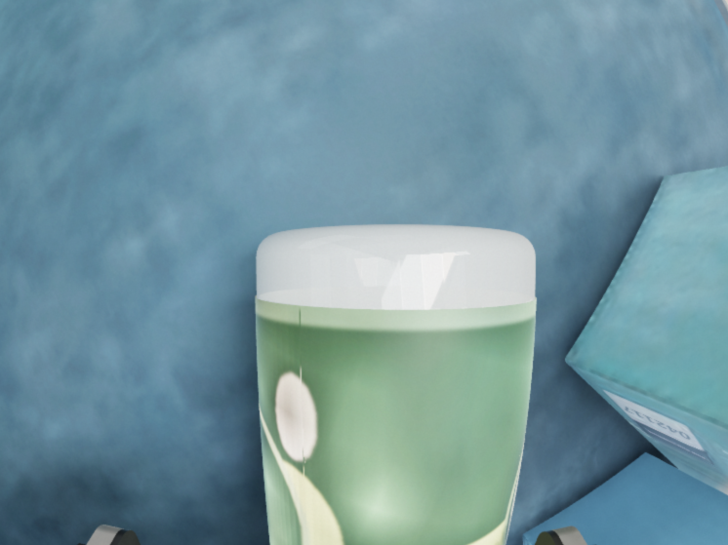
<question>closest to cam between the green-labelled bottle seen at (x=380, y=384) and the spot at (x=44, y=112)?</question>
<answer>The green-labelled bottle seen at (x=380, y=384)</answer>
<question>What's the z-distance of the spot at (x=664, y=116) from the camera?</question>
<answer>Roughly 14.5 centimetres</answer>
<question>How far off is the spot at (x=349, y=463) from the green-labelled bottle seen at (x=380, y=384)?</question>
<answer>Roughly 1.5 centimetres</answer>
